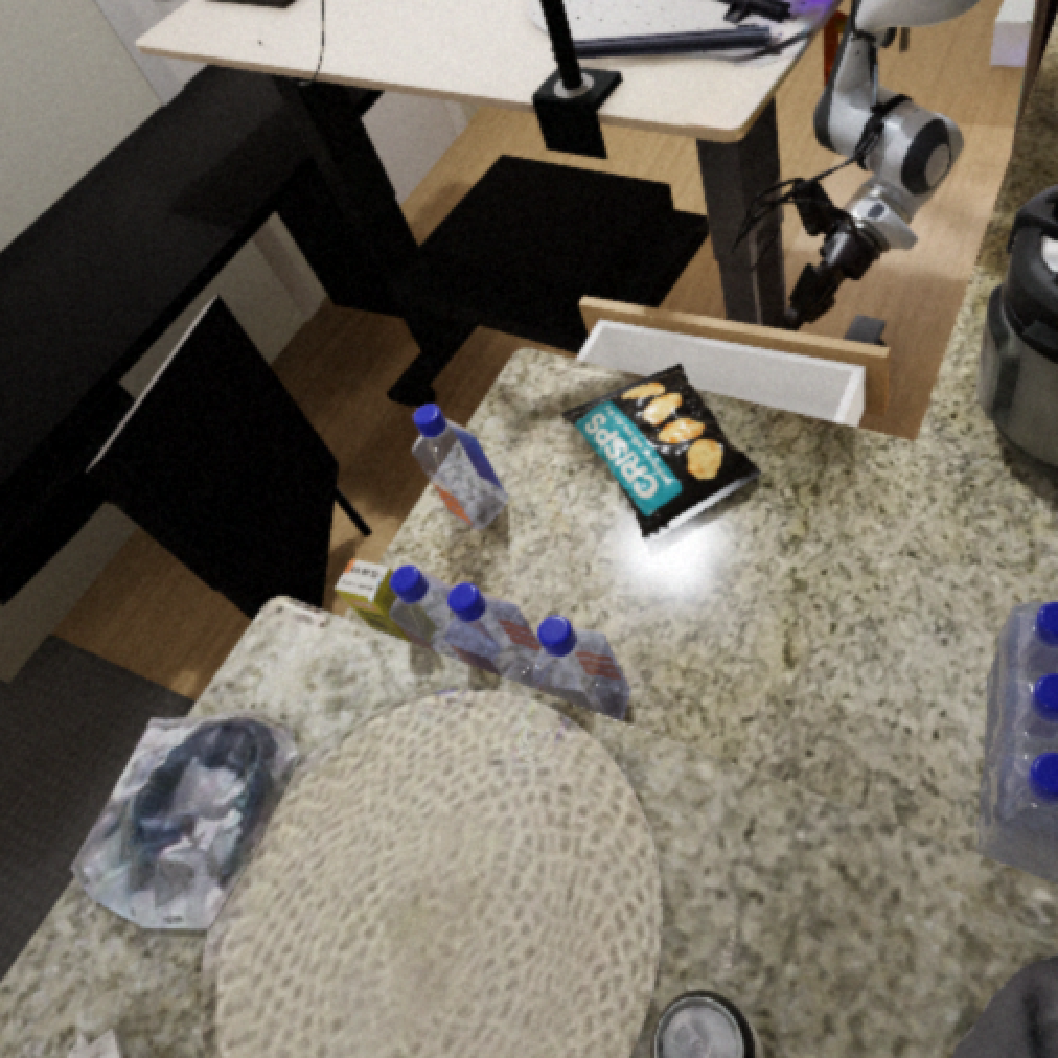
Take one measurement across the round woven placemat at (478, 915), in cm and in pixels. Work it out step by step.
Actual span ≈ 38.0 cm
Edges: (220, 915), (662, 915)
Span in the image = 662 - 220 = 442 px
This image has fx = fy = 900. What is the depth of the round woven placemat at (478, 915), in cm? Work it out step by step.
Distance = focal length * actual span / span in the image = 900 * 38.0 / 442 = 77.4 cm
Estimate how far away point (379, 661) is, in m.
0.889
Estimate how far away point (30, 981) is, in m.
0.775
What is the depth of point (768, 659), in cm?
93.0
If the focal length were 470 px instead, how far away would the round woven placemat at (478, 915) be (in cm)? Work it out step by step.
Distance = focal length * actual span / span in the image = 470 * 38.0 / 442 = 40.4 cm
